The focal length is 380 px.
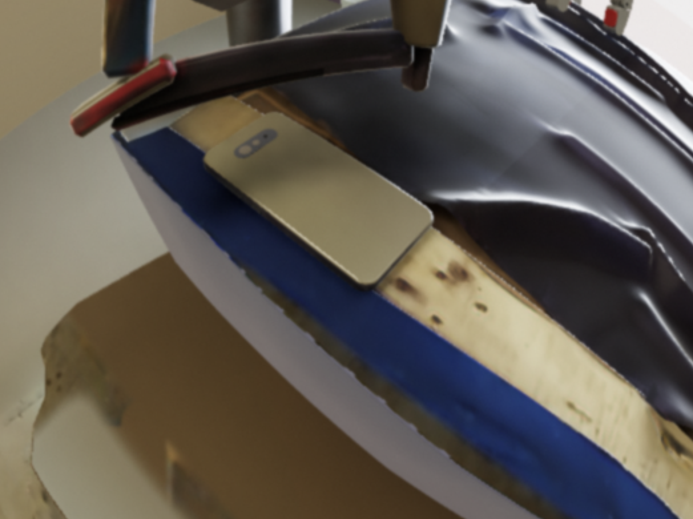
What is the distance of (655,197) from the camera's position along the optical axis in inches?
13.43

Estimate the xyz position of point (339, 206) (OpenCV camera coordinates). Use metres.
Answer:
(-0.005, -0.035, 0.253)

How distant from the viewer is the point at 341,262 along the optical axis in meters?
0.231

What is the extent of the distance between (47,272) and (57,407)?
141.3 centimetres

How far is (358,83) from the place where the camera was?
1.206ft

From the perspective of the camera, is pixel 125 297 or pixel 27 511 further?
pixel 27 511

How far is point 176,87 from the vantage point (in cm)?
17.0

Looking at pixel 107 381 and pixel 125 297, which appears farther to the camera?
pixel 125 297

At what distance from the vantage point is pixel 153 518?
327 millimetres

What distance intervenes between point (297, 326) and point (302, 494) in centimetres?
26.8

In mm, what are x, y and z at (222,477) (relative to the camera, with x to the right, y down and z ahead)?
(-145, 247, 366)

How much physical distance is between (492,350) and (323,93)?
0.920 feet

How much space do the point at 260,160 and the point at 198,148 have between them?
0.062 metres

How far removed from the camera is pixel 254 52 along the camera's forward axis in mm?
176

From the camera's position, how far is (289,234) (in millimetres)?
245

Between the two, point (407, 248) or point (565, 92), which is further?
point (565, 92)

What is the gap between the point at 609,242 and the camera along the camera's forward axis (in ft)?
0.881
